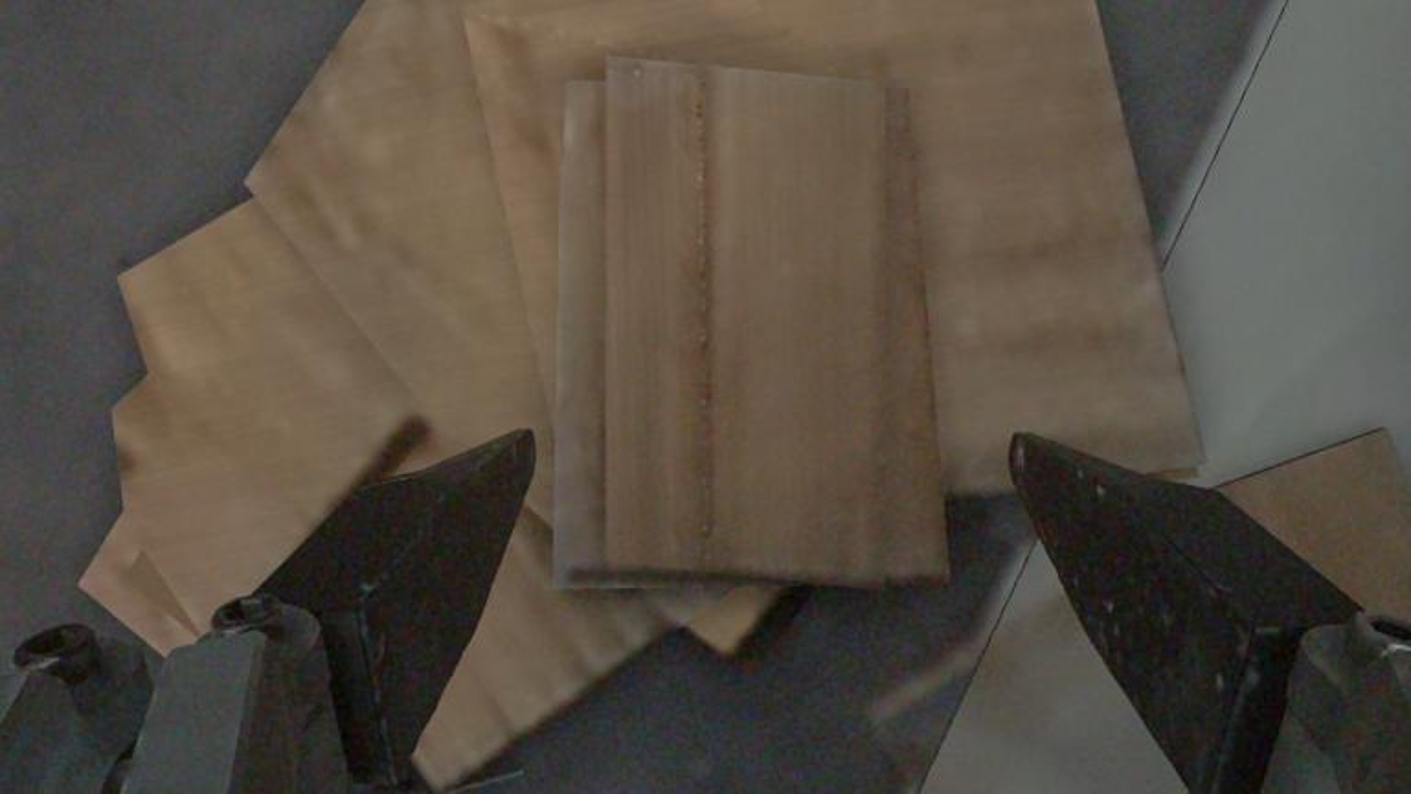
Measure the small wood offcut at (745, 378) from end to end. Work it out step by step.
Physical size ≈ 11.4 cm
Edges: (745, 69), (745, 575)
Apparent size = 575 - 69 = 506 px
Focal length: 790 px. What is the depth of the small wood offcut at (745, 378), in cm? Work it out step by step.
Distance from the camera = focal length * physical size / apparent size = 790 * 11.4 / 506 = 17.8 cm
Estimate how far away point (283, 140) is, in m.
0.187
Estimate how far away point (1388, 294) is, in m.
0.197
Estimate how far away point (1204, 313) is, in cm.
19.8
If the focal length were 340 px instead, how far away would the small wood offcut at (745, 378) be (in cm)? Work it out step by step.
Distance from the camera = focal length * physical size / apparent size = 340 * 11.4 / 506 = 7.7 cm
